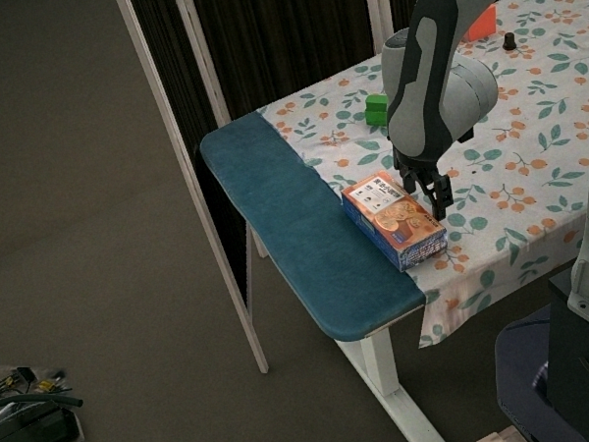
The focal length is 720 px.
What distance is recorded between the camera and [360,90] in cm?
165.5

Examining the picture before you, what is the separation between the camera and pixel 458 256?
1.221m

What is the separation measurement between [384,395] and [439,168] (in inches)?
28.42

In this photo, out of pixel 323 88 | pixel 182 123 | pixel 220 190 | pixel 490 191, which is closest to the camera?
pixel 490 191

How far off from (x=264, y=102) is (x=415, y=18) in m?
1.157

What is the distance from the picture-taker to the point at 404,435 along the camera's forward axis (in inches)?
70.57

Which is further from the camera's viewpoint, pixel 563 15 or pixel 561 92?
pixel 563 15

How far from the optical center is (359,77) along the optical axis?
1697 mm

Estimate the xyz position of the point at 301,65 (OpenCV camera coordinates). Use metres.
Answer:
(0.020, -0.423, 1.962)

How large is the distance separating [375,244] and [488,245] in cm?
19.2

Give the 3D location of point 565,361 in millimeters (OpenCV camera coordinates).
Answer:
(460, 239, 1228)

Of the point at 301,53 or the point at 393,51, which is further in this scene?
the point at 301,53

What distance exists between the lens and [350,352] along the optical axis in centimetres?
199.1

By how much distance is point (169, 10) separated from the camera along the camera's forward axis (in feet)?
5.563

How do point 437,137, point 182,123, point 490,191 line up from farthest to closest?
point 182,123
point 490,191
point 437,137

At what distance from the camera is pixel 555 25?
5.533ft

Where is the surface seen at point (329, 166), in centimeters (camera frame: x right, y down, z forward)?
(7.1, -11.1, 147.5)

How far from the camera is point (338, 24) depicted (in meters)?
1.896

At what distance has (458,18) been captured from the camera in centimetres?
87.1

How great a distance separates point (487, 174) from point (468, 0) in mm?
546

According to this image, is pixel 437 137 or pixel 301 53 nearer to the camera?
pixel 437 137

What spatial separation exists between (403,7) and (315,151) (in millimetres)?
748

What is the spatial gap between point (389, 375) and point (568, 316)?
2.420ft
